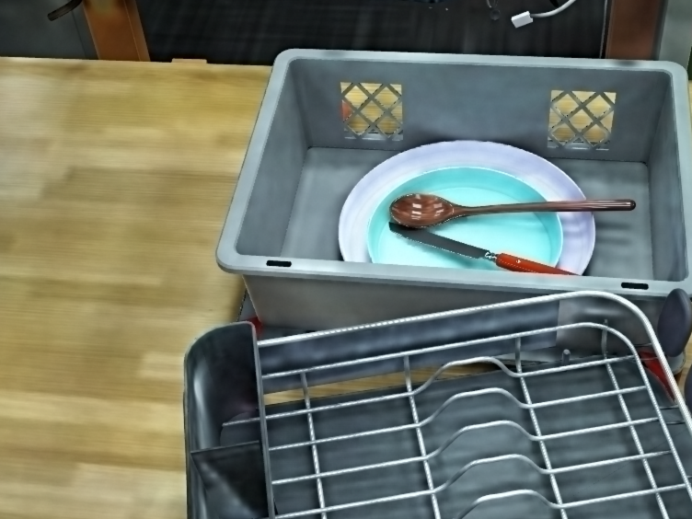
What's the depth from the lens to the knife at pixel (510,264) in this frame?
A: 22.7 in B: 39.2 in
B: 39.2 in
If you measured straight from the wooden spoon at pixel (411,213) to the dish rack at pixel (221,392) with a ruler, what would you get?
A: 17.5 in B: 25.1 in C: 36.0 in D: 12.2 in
D: 12.2 in
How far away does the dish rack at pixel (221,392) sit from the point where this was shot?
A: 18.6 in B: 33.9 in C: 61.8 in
B: 33.9 in
